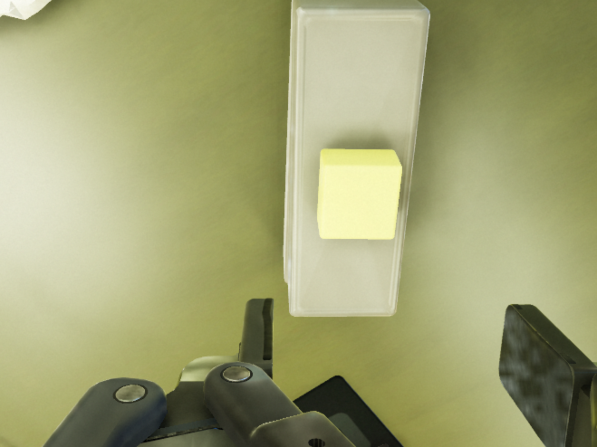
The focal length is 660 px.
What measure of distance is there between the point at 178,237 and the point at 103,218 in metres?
0.04

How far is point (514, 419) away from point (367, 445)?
88 mm

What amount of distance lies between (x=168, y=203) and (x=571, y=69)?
19.3cm

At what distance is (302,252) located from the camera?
266 millimetres

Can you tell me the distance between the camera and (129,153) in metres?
0.30

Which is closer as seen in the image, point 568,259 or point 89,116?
point 89,116

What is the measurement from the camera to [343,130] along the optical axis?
0.797 feet

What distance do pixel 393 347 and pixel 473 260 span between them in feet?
0.22

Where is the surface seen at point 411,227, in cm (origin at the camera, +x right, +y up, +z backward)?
(5.6, -0.2, -32.6)

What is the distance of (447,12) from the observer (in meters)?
0.28

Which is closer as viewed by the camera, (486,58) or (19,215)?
(486,58)

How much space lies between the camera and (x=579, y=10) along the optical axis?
281 mm

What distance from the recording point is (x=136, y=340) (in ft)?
1.16

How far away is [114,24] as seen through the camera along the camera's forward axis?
0.28 m

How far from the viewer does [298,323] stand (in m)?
0.35

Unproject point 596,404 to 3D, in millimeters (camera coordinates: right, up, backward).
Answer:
(52, -32, -116)

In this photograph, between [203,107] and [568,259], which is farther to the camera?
[568,259]

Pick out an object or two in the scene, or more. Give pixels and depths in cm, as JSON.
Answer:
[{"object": "gray block", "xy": [347, 88], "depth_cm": 23.6}, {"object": "yellow block", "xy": [350, 193], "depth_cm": 23.6}]
